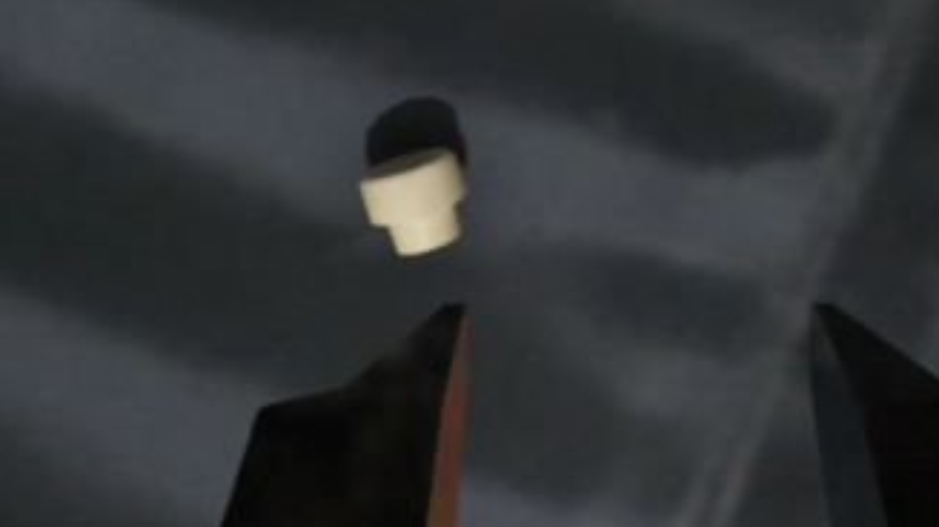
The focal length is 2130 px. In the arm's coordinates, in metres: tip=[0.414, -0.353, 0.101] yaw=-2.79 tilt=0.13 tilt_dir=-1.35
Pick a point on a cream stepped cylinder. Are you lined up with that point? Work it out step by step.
Cream stepped cylinder: pixel (430, 176)
Where the gripper would land: (611, 134)
Offset right in the picture ≈ -0.022 m
Offset up in the picture ≈ -0.003 m
Picture right, in the arm's axes = (cos(yaw), sin(yaw)) = (cos(-2.79), sin(-2.79)) = (-0.939, -0.344)
Picture up, in the arm's axes = (-sin(yaw), cos(yaw)) = (0.344, -0.939)
Move = offset right × picture right + offset up × picture up = -0.022 × (-0.939, -0.344) + (-0.003) × (0.344, -0.939) = (0.020, 0.010) m
Target = tip + move = (0.414, -0.353) + (0.020, 0.010) = (0.434, -0.343) m
Distance to move = √(0.020² + 0.010²) = 0.022 m
Lined up (within 0.02 m)? 0.022 ≥ 0.02, so no
